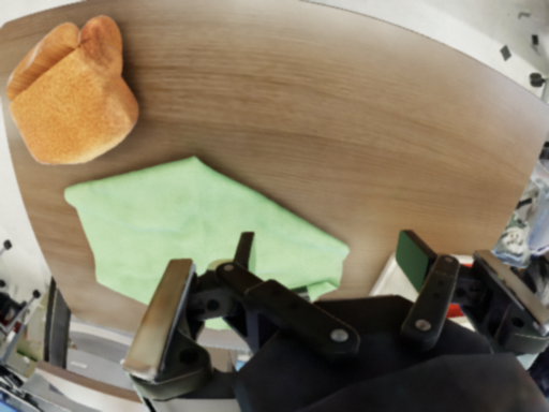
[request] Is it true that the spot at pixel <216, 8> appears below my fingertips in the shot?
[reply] No.
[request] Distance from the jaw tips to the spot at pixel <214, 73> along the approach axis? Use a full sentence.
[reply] Looking down the gripper's axis, the fingertips are behind the spot at pixel <214, 73> by 6.1cm.
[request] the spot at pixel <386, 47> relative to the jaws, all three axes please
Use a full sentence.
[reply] To touch the spot at pixel <386, 47>, the robot must shift its gripper 5.6cm right, 13.2cm up and 6.0cm forward.
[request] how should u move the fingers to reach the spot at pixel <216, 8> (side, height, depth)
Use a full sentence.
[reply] My fingers reach the spot at pixel <216, 8> once I move 7.6cm left, 15.7cm up and 4.9cm forward.
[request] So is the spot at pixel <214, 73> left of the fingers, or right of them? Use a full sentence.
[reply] The spot at pixel <214, 73> is positioned to the gripper's left.
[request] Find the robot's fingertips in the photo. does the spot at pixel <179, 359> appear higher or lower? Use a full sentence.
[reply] In the photo, the spot at pixel <179, 359> appears lower than the robot's fingertips.
